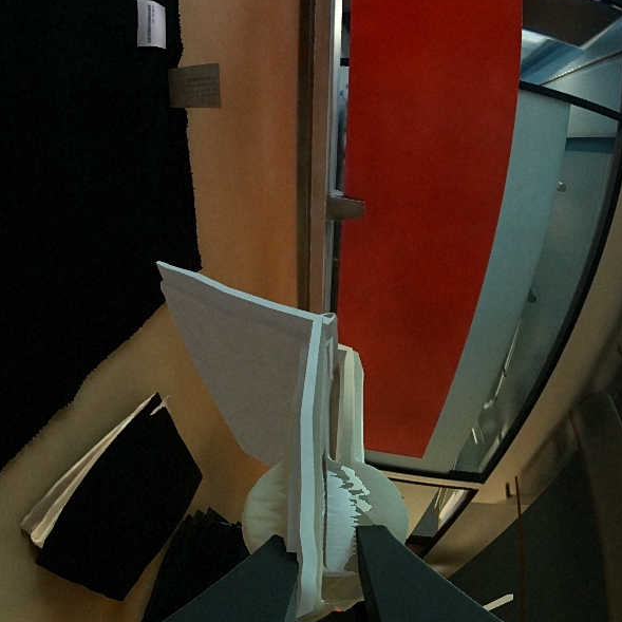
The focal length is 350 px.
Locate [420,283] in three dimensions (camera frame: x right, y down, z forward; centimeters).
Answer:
(22.8, -5.7, 69.7)

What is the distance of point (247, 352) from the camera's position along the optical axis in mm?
122

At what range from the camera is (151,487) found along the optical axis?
246mm

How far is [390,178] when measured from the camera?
0.60 metres

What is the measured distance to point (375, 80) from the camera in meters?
0.51

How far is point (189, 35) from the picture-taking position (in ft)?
0.74

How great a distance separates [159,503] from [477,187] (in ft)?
2.19

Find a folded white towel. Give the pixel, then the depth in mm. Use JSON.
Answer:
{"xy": [313, 505], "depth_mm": 60}

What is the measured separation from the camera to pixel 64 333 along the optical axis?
18.1 centimetres

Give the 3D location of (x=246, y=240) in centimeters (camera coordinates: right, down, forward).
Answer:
(-8.4, -9.1, 43.9)

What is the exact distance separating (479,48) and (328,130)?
12.45 inches

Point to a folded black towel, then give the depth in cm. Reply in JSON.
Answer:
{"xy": [100, 512], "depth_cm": 19.0}

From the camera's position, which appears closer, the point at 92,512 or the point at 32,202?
the point at 32,202

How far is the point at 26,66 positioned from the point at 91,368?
0.20 metres

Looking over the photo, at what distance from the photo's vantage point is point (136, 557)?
0.22m

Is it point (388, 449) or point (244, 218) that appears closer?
point (244, 218)

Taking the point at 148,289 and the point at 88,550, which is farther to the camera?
the point at 148,289

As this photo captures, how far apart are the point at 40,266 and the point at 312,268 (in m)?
0.58

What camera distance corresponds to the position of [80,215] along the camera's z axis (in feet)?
0.58
